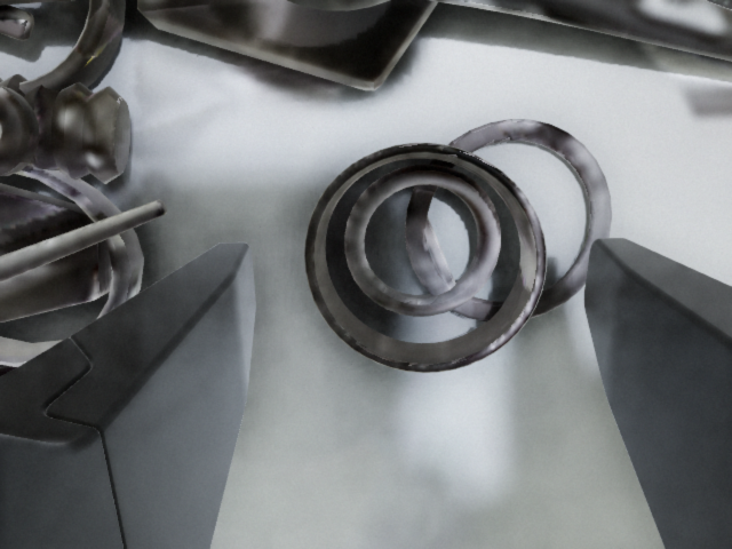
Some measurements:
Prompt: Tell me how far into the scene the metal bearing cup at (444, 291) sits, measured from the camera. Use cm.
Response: Measured from the camera, the metal bearing cup at (444, 291) is 13.0 centimetres away.

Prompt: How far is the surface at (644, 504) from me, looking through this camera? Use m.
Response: The range from the camera to the surface at (644, 504) is 0.140 metres.

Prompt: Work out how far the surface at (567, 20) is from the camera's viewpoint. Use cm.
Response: The camera is separated from the surface at (567, 20) by 11.4 centimetres.

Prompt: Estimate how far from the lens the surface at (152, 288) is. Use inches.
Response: The surface at (152, 288) has a depth from the camera of 3.6 inches.

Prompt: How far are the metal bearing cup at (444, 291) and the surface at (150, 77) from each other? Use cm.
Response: The Euclidean distance from the metal bearing cup at (444, 291) to the surface at (150, 77) measures 5.6 centimetres.

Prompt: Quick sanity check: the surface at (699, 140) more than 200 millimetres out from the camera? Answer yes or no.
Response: no

